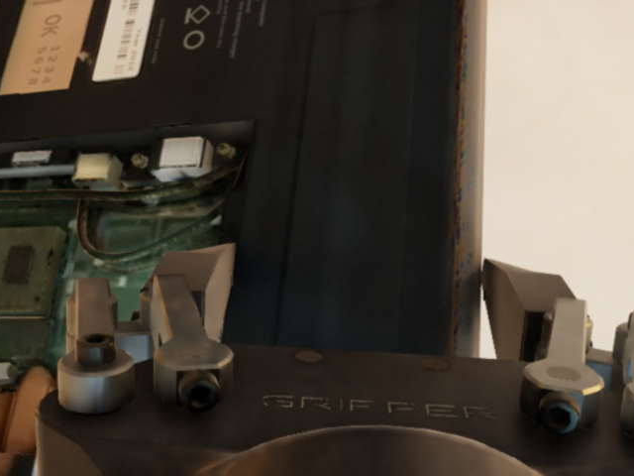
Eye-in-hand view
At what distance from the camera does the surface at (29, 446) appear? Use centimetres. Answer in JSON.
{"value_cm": 23.5}
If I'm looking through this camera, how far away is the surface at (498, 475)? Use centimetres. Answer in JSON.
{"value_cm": 8.9}
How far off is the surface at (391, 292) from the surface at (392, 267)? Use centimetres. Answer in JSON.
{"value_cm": 0.6}
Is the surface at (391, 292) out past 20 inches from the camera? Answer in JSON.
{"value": false}
